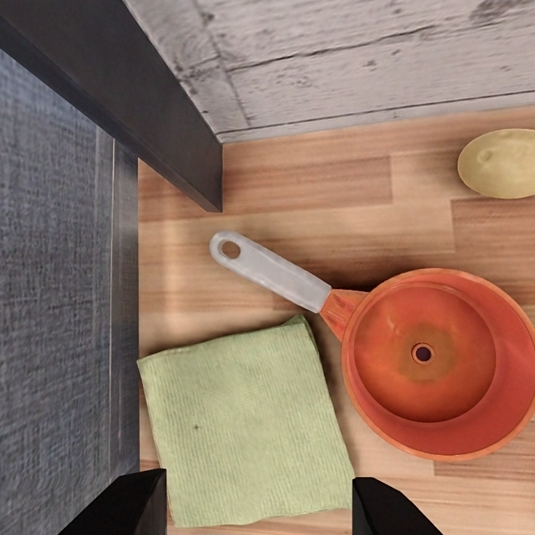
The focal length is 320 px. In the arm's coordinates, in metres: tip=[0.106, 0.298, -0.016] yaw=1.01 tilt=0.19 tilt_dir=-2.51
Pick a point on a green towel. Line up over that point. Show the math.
Green towel: at (235, 444)
Spot straight below the gripper: (287, 411)
Offset right in the image ≈ -0.029 m
Offset up in the image ≈ -0.020 m
Image right, in the arm's axes = (cos(yaw), sin(yaw)) = (cos(1.01), sin(1.01)) = (0.532, 0.847)
Image up, in the arm's axes = (-sin(yaw), cos(yaw)) = (-0.847, 0.532)
Move = offset right × image right + offset up × image up = -0.029 × (0.532, 0.847) + (-0.020) × (-0.847, 0.532) = (0.002, -0.035) m
Goal = tip + move = (0.106, 0.298) + (0.002, -0.035) = (0.108, 0.263) m
Length of the move = √(0.002² + (-0.035)²) = 0.035 m
Lined up already (within 0.02 m)? 0.035 ≥ 0.02, so no
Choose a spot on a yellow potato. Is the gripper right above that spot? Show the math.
Yellow potato: at (481, 168)
Spot straight below the gripper: (287, 411)
Offset right in the image ≈ 0.095 m
Offset up in the image ≈ 0.122 m
Image right, in the arm's axes = (cos(yaw), sin(yaw)) = (cos(1.01), sin(1.01)) = (0.532, 0.847)
Image up, in the arm's axes = (-sin(yaw), cos(yaw)) = (-0.847, 0.532)
Move = offset right × image right + offset up × image up = 0.095 × (0.532, 0.847) + 0.122 × (-0.847, 0.532) = (-0.053, 0.145) m
Goal = tip + move = (0.106, 0.298) + (-0.053, 0.145) = (0.053, 0.443) m
Length of the move = √((-0.053)² + 0.145²) = 0.154 m
Lined up (within 0.02 m)? 0.154 ≥ 0.02, so no
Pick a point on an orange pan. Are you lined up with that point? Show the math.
Orange pan: at (453, 350)
Spot straight below the gripper: (287, 411)
Offset right in the image ≈ 0.087 m
Offset up in the image ≈ 0.032 m
Image right, in the arm's axes = (cos(yaw), sin(yaw)) = (cos(1.01), sin(1.01)) = (0.532, 0.847)
Image up, in the arm's axes = (-sin(yaw), cos(yaw)) = (-0.847, 0.532)
Move = offset right × image right + offset up × image up = 0.087 × (0.532, 0.847) + 0.032 × (-0.847, 0.532) = (0.019, 0.091) m
Goal = tip + move = (0.106, 0.298) + (0.019, 0.091) = (0.125, 0.389) m
Length of the move = √(0.019² + 0.091²) = 0.093 m
Lined up (within 0.02 m)? 0.093 ≥ 0.02, so no
